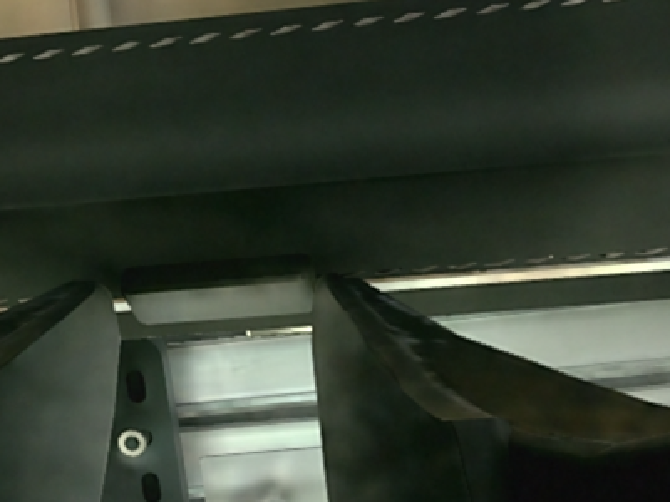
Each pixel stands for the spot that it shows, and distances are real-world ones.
Measure the straight-line distance from the spot at pixel (x=10, y=362) to the spot at pixel (x=665, y=154).
roughly 2.7 inches

Depth estimate for the spot at pixel (x=404, y=72), please.
Its depth is about 4.2 inches.

Compute the depth of the spot at pixel (x=10, y=362) in camera coordinates.
I'd estimate 2.7 inches.

Give me the depth of the spot at pixel (x=546, y=417).
Close to 2.1 inches.

